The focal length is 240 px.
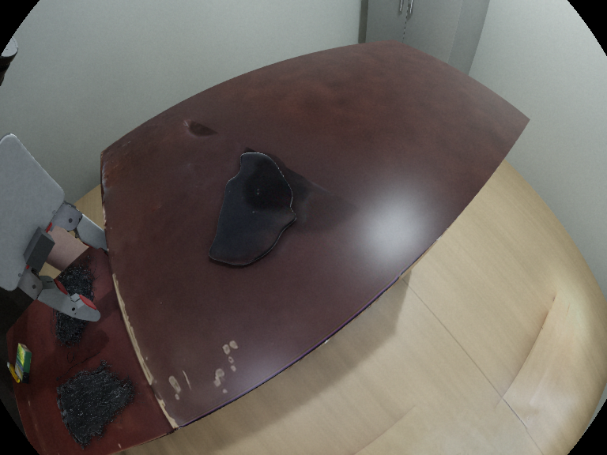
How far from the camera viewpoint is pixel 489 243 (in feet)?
3.894

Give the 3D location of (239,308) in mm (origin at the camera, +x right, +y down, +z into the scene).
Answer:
(-53, 67, 186)

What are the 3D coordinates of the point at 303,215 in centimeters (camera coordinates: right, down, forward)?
(0.0, -1.2, 22.8)

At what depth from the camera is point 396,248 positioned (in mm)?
207

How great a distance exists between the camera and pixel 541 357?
2.540 ft

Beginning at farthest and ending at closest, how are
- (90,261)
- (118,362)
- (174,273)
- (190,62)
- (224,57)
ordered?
1. (224,57)
2. (190,62)
3. (90,261)
4. (118,362)
5. (174,273)

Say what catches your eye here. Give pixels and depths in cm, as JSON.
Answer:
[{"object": "flat black blob", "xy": [263, 207], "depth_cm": 22.1}]

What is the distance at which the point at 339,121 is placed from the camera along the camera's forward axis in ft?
0.984

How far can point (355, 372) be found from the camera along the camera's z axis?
0.919 meters

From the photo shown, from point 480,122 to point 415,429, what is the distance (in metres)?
1.206

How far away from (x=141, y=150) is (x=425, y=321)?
1.246 m

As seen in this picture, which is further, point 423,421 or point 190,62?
point 190,62

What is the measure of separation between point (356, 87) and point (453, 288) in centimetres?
115.7

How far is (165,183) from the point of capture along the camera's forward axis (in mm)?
259

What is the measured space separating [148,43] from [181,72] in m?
0.378

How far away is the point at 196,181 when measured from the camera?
0.843 ft

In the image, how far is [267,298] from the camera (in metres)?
0.190

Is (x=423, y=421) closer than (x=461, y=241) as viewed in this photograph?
Yes
